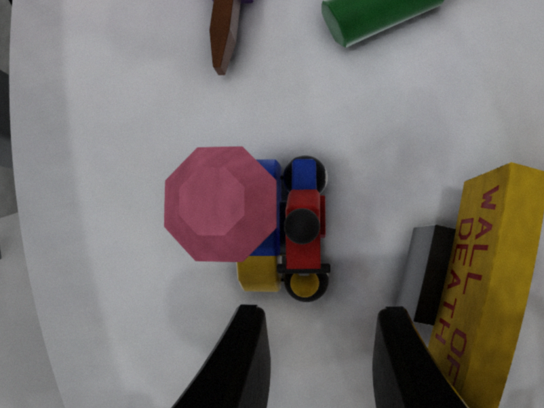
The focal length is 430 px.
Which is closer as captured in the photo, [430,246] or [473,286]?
[473,286]

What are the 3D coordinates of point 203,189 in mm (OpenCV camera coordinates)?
(-11, -2, 70)

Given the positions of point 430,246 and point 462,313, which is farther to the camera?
point 430,246

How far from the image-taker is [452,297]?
98 mm

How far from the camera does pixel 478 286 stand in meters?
0.082

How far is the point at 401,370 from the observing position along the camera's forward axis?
0.075 meters

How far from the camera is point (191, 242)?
72mm

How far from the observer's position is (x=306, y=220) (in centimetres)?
10.2

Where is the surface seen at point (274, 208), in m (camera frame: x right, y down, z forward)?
(0.000, 0.001, 0.073)

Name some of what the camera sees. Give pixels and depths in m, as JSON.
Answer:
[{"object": "motorcycle", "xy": [226, 199], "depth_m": 0.069}, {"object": "sign", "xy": [491, 233], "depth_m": 0.082}]

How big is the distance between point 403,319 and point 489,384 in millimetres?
24

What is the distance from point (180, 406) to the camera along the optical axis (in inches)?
2.72

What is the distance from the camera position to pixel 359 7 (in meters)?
0.127

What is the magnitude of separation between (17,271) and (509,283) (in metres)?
0.796

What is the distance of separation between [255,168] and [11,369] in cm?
83.6

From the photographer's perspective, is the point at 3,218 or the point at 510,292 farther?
the point at 3,218

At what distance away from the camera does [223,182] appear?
0.228 ft

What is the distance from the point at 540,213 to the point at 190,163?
0.070m
